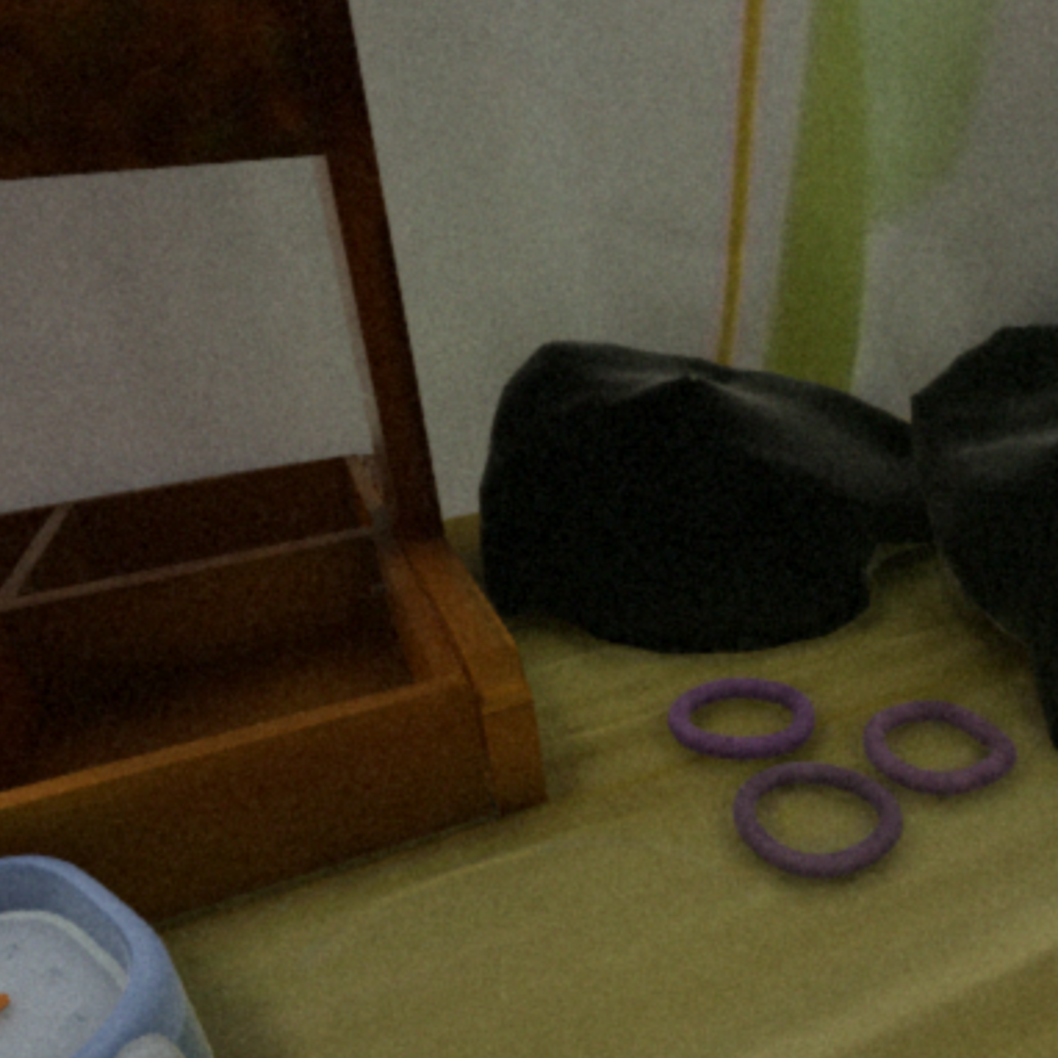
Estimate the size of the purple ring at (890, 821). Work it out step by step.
Actual span ≈ 4.1 cm
Opposite edges: (734, 819), (902, 819)
Span in pixels = 902 - 734 = 168 px
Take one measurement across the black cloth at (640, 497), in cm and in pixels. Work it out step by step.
Actual span ≈ 17.8 cm
Opposite edges: (484, 468), (907, 549)
Span in pixels = √((907 - 484)² + (549 - 468)²) = 431 px
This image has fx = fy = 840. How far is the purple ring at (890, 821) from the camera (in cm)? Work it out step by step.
Distance from the camera = focal length · actual span / span in pixels = 840 · 4.1 / 168 = 20.5 cm
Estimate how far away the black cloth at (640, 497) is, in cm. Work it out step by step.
Distance from the camera = focal length · actual span / span in pixels = 840 · 17.8 / 431 = 34.7 cm
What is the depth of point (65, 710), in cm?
29.3
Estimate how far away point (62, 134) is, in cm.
20.6
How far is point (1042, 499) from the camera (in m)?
0.28
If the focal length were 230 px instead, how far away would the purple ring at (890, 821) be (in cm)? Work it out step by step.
Distance from the camera = focal length · actual span / span in pixels = 230 · 4.1 / 168 = 5.6 cm
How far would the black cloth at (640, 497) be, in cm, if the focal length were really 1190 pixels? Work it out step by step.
Distance from the camera = focal length · actual span / span in pixels = 1190 · 17.8 / 431 = 49.1 cm
